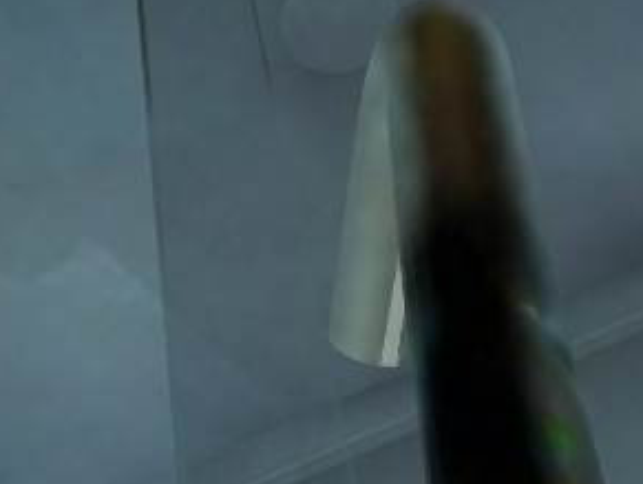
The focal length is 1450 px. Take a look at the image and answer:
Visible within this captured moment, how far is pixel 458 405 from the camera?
0.573 feet

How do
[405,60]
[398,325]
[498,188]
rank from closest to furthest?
[498,188] < [405,60] < [398,325]

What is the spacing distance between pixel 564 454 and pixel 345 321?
0.376 ft

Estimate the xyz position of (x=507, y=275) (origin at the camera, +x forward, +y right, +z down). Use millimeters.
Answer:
(188, 24, 4)

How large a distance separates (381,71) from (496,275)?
0.225 feet

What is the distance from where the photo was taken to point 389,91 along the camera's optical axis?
0.232m

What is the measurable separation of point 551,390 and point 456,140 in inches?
1.92

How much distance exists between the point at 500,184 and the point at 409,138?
0.065ft

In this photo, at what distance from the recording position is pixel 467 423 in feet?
0.564

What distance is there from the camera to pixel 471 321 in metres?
0.183

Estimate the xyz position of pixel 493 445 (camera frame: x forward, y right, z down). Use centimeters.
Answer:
(16.8, 2.0, 2.3)

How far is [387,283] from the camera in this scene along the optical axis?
27.2 centimetres

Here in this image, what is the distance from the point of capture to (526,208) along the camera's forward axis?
202 mm

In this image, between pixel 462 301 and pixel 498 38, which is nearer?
pixel 462 301

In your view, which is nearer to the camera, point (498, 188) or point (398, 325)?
point (498, 188)

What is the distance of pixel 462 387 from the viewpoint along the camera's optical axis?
17.6cm

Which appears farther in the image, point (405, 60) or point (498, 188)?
point (405, 60)

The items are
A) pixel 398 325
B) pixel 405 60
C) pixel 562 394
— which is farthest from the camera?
pixel 398 325

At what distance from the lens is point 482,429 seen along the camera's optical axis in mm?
170

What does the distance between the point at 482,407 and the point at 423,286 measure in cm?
2.6

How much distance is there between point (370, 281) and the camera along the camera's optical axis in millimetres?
273

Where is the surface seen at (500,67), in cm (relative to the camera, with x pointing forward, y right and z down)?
(22.9, 2.8, -2.7)

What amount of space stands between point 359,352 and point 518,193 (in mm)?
83
